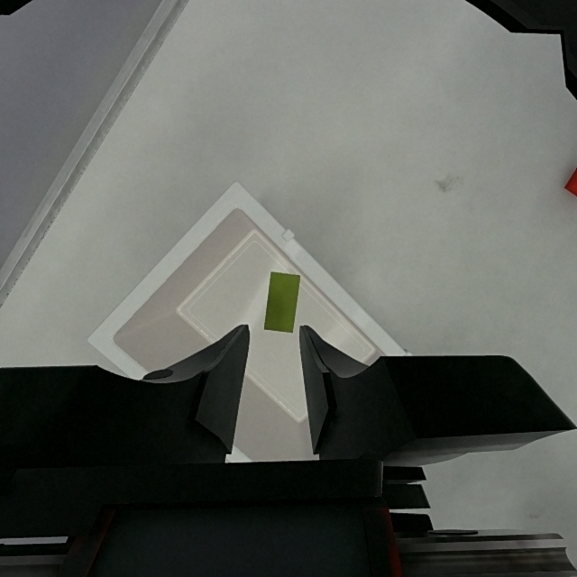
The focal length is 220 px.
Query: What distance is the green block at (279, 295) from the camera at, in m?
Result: 0.190 m
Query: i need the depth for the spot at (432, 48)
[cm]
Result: 18.7 cm
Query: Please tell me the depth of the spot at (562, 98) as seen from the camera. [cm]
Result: 19.4 cm
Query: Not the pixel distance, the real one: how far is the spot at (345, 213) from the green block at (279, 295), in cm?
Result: 9.4 cm
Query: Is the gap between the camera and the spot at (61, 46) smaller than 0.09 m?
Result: no
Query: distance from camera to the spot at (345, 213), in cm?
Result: 20.0 cm
